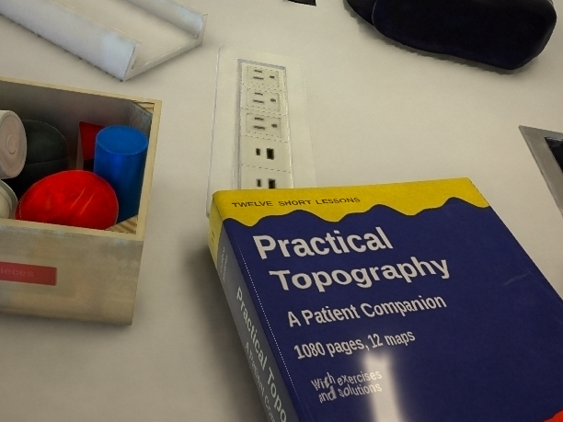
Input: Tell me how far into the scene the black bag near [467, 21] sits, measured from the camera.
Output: Around 28.8 inches.
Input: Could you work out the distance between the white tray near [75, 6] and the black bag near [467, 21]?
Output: Close to 14.8 inches.
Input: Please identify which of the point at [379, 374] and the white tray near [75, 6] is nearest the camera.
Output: It looks like the point at [379, 374] is nearer.
